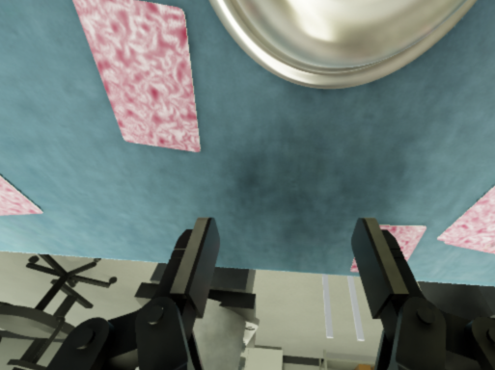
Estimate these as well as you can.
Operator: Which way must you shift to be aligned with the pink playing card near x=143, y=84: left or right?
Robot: Left.
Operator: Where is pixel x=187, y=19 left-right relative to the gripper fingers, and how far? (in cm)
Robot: 5.1 cm left.
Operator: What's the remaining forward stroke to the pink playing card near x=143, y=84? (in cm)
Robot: 7.7 cm.
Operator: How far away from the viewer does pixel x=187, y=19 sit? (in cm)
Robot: 12.0 cm.
